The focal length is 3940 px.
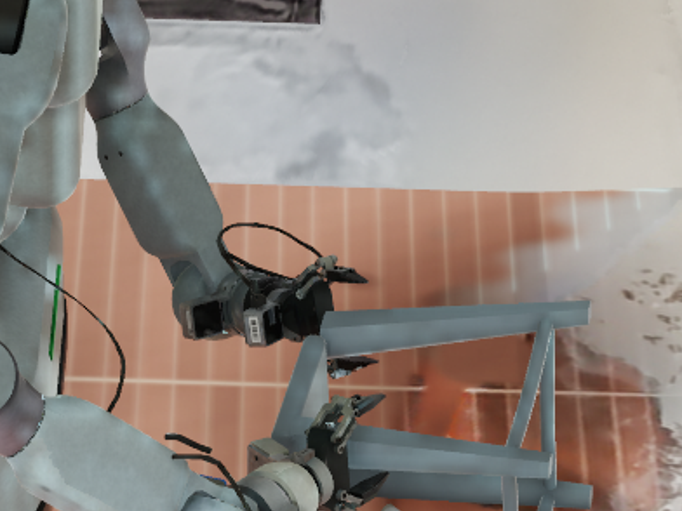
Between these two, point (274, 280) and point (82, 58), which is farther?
point (274, 280)

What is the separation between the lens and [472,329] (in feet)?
13.886

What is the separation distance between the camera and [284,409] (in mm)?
4134

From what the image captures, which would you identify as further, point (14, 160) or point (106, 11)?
point (106, 11)

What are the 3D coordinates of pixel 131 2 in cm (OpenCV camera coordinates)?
(-23.3, -28.2, 438.3)

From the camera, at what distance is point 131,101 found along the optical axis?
173.17 inches

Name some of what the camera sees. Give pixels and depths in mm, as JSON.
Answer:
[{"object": "blue-grey stool", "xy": [503, 473], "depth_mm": 4037}]

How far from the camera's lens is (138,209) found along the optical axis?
14.550ft

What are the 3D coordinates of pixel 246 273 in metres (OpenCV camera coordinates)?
(-0.106, 0.020, 4.411)

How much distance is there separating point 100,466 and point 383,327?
56.9 cm

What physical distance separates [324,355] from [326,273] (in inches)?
3.81

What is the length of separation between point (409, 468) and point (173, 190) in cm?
51.2

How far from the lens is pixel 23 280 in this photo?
425.2 cm

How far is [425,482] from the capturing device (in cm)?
436.6

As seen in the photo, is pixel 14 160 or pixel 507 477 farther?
pixel 507 477

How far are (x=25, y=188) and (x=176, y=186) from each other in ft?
1.261

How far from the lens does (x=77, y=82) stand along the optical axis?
3923 millimetres

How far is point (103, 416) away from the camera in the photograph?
3767 mm
